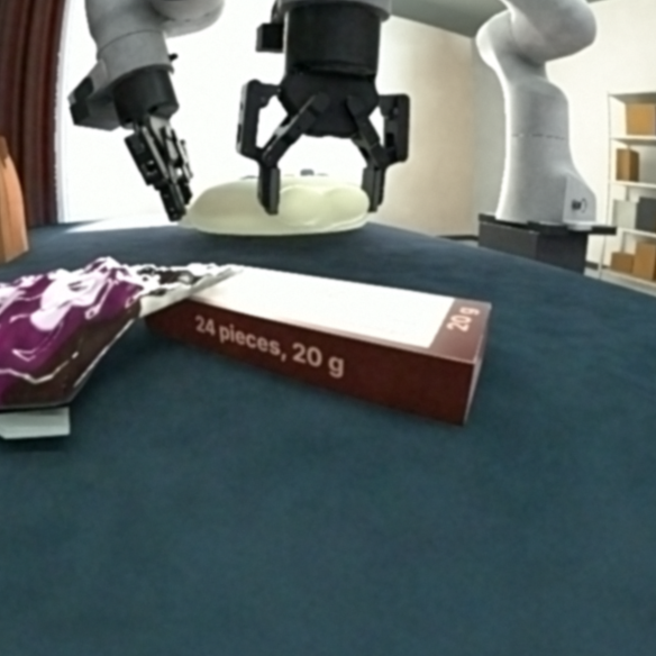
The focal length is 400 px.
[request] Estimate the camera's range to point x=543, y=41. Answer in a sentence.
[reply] In camera coordinates, point x=543, y=41 has a depth of 0.438 m.
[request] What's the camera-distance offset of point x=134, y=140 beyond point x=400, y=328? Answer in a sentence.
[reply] How much farther point x=134, y=140 is than point x=400, y=328 from the camera: 0.220 m.
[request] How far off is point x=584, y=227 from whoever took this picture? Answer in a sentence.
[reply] Along the camera's viewing axis, point x=584, y=227 is 0.531 m out.
